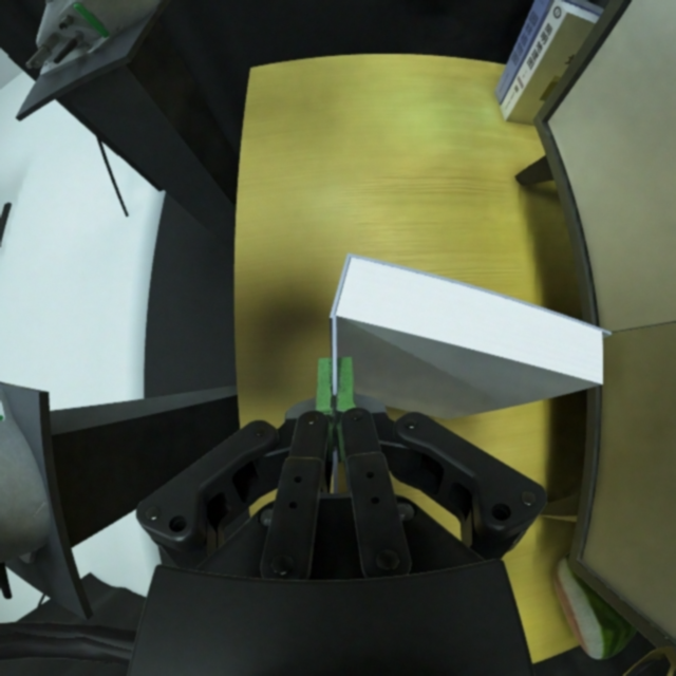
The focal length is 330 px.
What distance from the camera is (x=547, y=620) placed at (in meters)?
0.348

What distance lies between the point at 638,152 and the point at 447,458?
29.7cm

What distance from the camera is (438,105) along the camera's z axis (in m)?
0.433

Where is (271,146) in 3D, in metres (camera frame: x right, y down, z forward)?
(-0.101, -0.294, 0.440)

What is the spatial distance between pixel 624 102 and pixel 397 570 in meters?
0.359

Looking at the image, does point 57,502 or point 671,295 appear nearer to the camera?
point 671,295

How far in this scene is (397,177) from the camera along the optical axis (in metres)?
0.425

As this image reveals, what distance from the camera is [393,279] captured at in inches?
5.84

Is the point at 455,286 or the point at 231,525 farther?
the point at 231,525

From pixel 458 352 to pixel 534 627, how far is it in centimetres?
62.2

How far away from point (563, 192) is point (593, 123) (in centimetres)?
9.2

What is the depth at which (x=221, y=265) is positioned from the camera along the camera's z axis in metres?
1.199

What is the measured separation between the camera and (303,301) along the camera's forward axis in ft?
1.368

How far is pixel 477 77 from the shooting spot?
0.436 metres

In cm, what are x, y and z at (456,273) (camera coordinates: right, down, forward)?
(15.6, -8.5, 40.9)

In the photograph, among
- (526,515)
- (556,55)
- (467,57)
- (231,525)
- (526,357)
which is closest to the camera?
(526,515)

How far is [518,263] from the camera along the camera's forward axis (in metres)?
0.405
